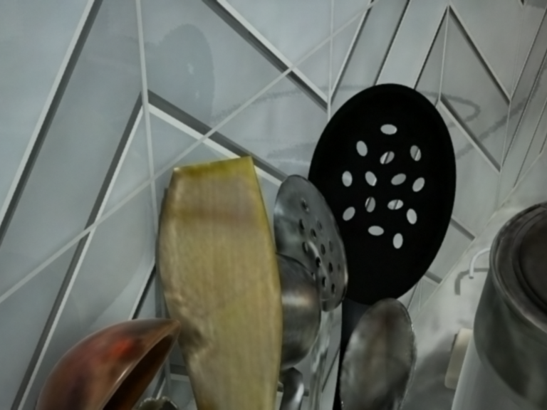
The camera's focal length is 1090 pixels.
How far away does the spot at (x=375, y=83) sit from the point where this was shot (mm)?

614mm.

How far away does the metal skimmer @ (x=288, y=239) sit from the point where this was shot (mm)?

524mm.

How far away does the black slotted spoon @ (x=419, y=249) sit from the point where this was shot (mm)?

505mm.

